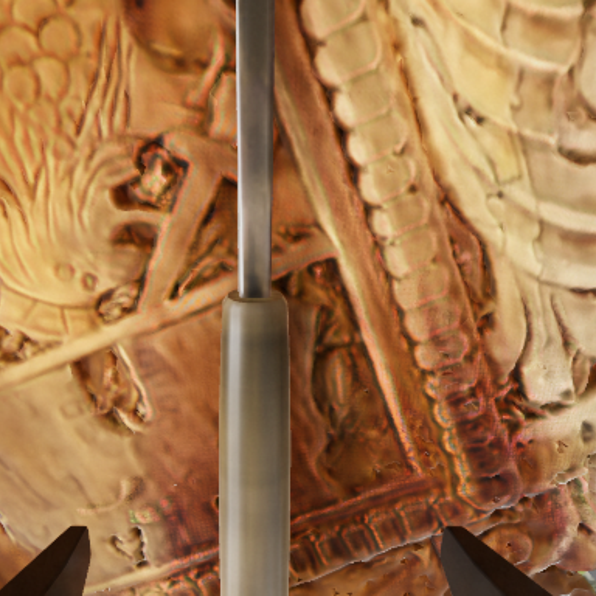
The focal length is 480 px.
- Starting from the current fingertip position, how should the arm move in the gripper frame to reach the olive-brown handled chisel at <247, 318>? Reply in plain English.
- 0.2 inches left, 2.1 inches up and 0.7 inches forward in the hand's frame.
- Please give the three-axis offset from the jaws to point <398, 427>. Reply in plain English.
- Move the gripper 1.7 inches right, 0.4 inches up and 1.4 inches forward.
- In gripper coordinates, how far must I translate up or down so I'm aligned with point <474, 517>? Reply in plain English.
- For the arm to point straight at point <474, 517>, its up/down shift in the gripper's own frame is 1.0 inches down.
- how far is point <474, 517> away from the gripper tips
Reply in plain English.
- Approximately 3.4 inches.
